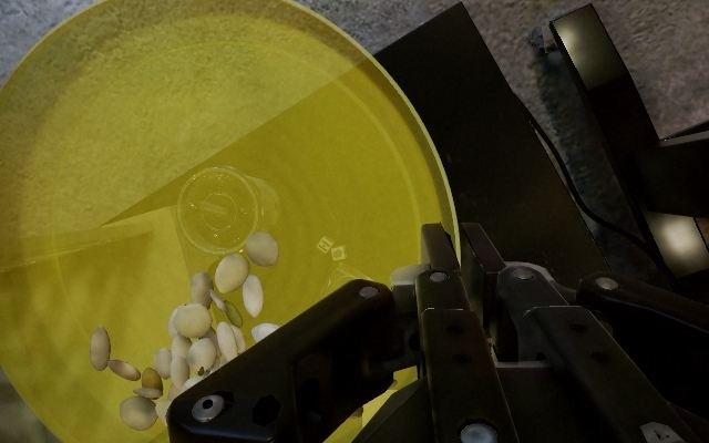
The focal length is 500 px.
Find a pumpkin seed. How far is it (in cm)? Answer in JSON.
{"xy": [102, 351], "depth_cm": 20.1}
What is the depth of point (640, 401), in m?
0.08
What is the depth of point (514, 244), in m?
0.60
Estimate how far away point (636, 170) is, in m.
0.79
